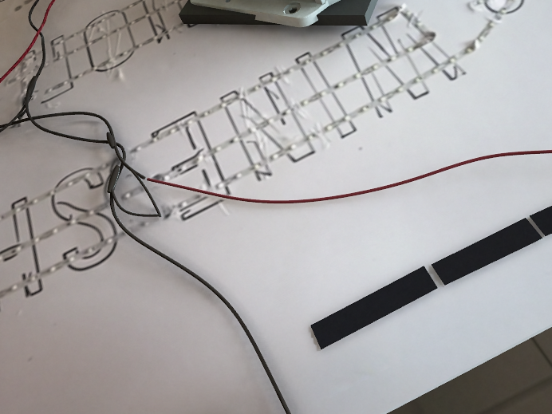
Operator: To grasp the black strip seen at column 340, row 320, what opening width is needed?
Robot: 1.8 cm
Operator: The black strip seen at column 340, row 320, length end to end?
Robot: 9.3 cm
